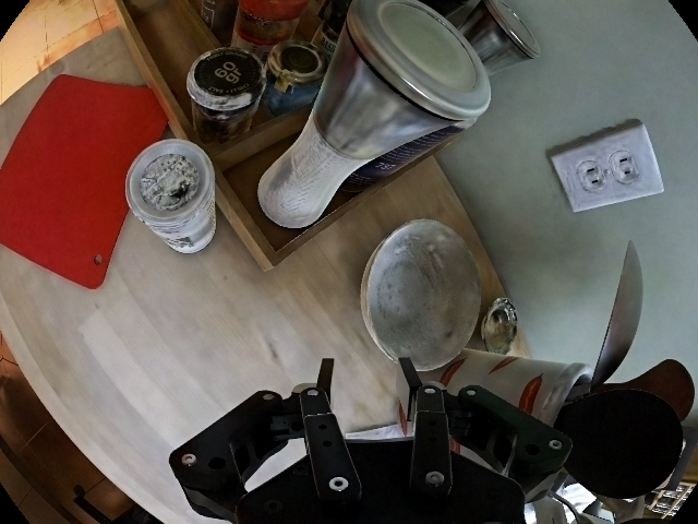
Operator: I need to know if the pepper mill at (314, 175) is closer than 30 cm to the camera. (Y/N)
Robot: Y
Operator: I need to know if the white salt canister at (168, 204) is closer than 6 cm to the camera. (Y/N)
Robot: N
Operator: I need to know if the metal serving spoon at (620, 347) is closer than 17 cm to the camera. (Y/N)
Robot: Y
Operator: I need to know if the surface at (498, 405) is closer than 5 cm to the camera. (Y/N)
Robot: N
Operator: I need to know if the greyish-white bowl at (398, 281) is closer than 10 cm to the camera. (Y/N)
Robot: N
